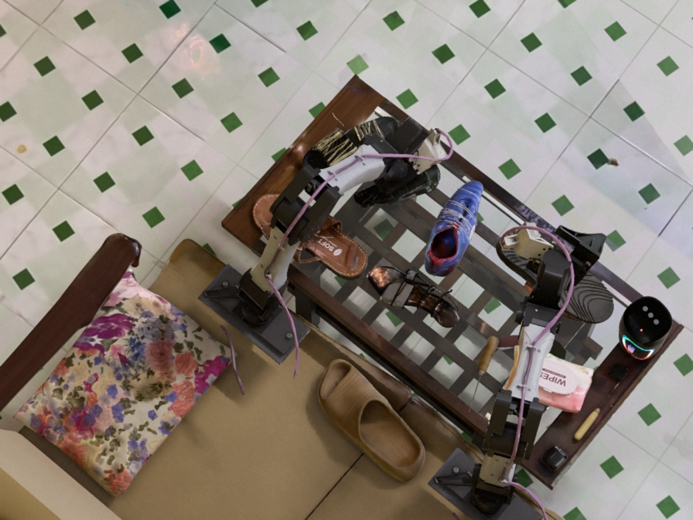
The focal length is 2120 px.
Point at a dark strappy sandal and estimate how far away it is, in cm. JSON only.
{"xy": [403, 290], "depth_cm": 443.8}
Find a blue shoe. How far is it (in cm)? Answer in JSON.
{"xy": [446, 238], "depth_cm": 450.5}
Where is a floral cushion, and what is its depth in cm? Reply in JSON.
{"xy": [132, 340], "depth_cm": 443.4}
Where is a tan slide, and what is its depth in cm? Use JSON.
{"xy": [362, 418], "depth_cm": 445.6}
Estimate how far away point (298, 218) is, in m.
4.089
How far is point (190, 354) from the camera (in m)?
4.460
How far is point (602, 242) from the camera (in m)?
4.208
